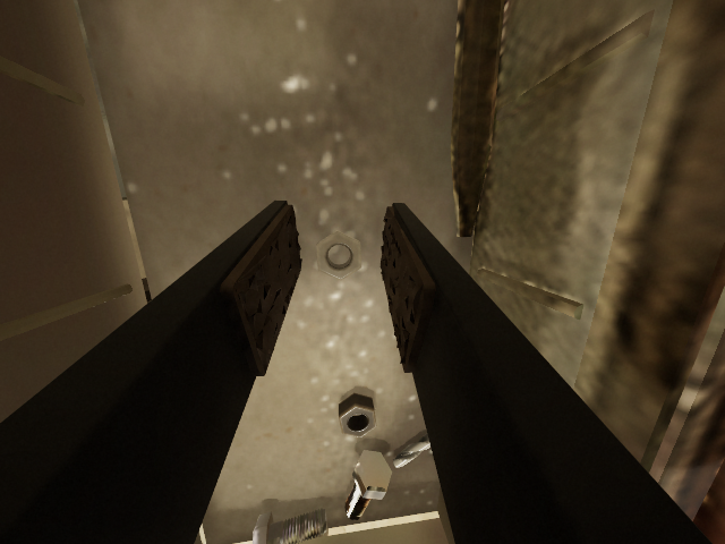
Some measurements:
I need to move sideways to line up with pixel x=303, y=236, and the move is 0.015 meters to the left.
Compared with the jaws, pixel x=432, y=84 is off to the right.
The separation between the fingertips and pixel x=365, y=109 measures 0.045 meters.
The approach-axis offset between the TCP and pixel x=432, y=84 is 0.026 meters.
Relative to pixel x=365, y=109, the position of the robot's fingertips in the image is lower.
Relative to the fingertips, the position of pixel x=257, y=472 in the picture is lower.
